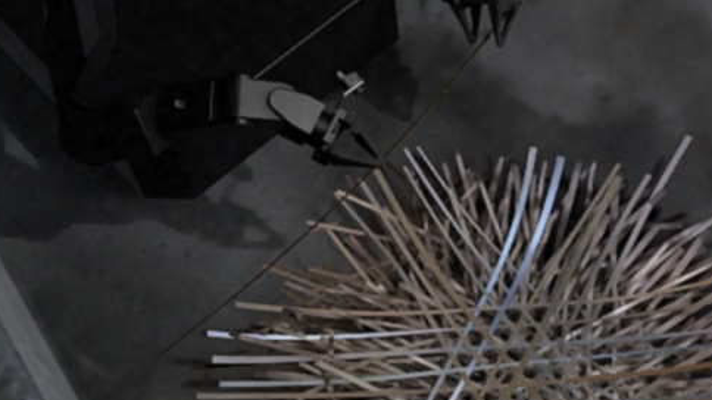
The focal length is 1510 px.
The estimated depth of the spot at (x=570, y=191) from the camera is two hundred fifty-nine centimetres.
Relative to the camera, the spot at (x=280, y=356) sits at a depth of two hundred forty-five centimetres.
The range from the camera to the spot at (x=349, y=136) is two hundred twenty-six centimetres.
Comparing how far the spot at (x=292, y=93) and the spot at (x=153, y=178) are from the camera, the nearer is the spot at (x=292, y=93).
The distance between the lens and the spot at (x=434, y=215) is two hundred fifty-six centimetres.
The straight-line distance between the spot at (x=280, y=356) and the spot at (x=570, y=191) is fifty-eight centimetres.
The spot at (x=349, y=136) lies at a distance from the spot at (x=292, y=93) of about eleven centimetres.
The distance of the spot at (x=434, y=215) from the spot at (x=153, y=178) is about forty-nine centimetres.
